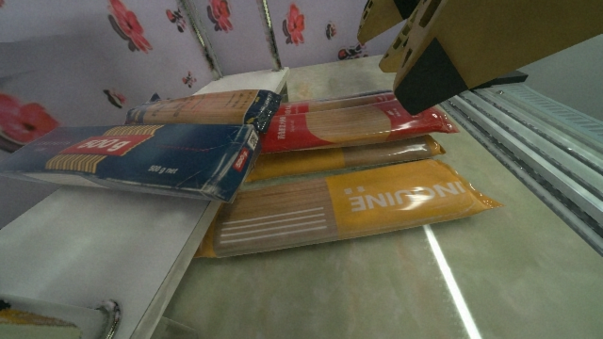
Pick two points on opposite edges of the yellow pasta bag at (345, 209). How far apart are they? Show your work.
Real span ≈ 7.6 cm
Endpoints: (339, 174), (350, 238)
Span in pixels = √((350 - 339)² + (238 - 174)²) = 65 px
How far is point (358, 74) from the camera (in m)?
0.539
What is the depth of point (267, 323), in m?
0.144
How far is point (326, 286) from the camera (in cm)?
15.6
